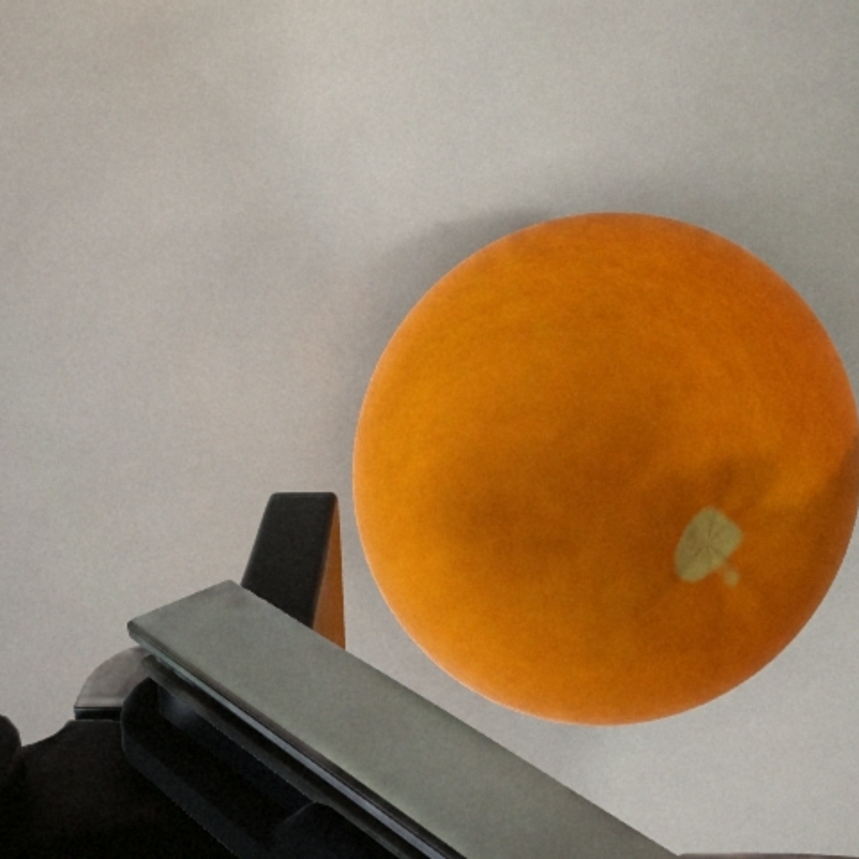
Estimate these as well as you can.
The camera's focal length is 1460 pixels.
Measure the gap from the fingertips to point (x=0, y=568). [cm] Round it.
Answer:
The gap is 10 cm.
